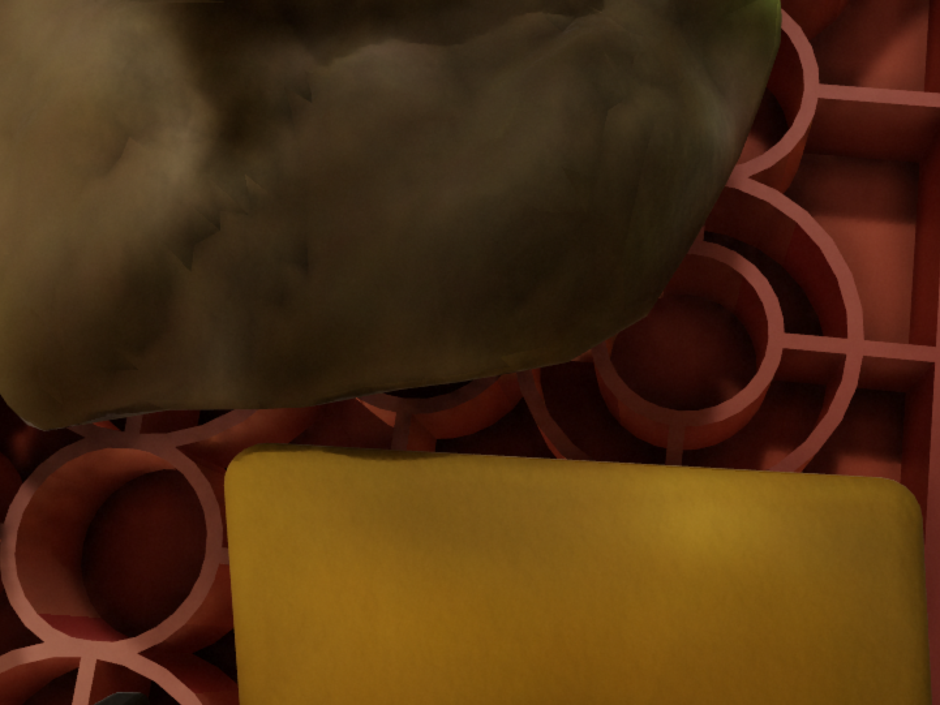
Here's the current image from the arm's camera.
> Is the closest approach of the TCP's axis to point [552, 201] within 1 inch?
no
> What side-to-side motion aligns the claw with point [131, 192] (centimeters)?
Estimate: 4.5 centimeters left.
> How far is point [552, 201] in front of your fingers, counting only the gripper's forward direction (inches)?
0.5 inches along the approach axis.
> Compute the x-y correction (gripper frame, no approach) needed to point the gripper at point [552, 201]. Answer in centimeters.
Move the gripper 0.6 centimeters left and 5.0 centimeters up.
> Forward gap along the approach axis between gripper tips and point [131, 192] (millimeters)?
About 19 millimeters.
